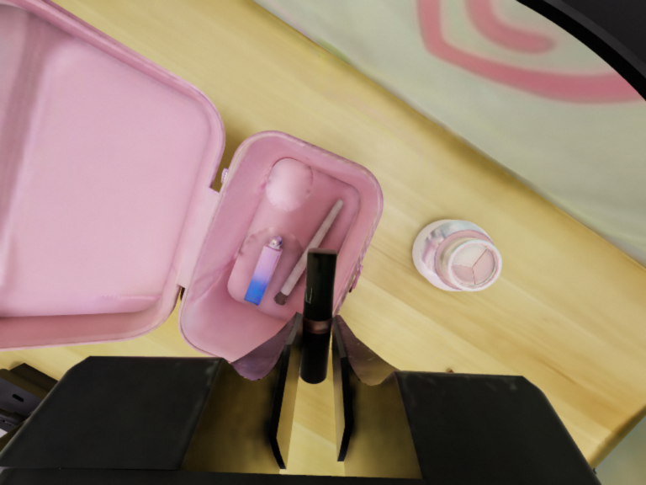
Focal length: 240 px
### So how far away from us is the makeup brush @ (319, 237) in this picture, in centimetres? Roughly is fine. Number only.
27

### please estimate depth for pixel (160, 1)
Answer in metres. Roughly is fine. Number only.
0.25

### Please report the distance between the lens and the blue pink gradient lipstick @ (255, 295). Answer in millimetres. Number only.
270

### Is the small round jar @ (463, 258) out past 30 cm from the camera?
no

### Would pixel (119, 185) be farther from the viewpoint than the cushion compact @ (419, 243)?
no

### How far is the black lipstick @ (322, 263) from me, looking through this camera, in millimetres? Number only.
128

